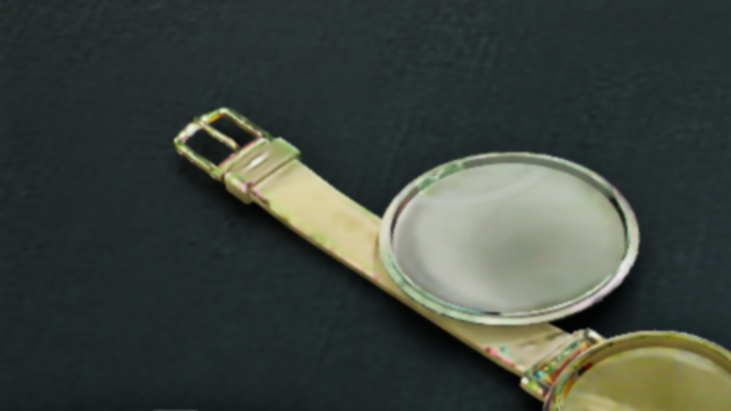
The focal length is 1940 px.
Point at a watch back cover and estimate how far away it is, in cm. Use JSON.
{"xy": [457, 217], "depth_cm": 29.7}
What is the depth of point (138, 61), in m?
0.331
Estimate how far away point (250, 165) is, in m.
0.305
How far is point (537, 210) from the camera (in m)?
0.298
